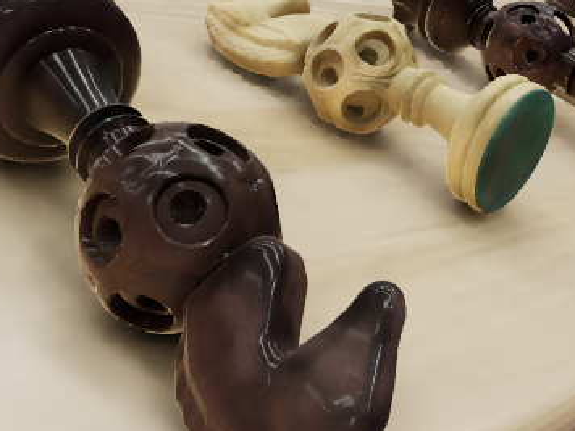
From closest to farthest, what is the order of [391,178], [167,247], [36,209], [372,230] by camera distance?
1. [167,247]
2. [36,209]
3. [372,230]
4. [391,178]

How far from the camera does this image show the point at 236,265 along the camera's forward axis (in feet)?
0.354

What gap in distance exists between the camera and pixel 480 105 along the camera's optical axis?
0.597 ft

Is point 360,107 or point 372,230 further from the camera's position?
point 360,107

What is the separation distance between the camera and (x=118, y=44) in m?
0.142

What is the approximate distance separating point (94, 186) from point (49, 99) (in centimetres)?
2.6

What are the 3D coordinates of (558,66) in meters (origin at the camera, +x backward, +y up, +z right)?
(-0.277, 0.046, 0.084)

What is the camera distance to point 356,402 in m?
0.094

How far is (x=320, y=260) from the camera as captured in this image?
155mm

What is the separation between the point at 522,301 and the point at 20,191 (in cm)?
9.0

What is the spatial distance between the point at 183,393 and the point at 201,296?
11mm

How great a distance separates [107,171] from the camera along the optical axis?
11.2 centimetres

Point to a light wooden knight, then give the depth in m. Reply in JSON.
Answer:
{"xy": [336, 63], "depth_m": 0.206}

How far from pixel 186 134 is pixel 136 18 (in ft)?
0.424

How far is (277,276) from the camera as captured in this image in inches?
4.16

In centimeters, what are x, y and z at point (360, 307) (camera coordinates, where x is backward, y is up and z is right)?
(-9.9, -1.0, 0.8)

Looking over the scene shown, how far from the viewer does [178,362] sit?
0.358 feet

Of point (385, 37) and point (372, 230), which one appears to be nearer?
point (372, 230)
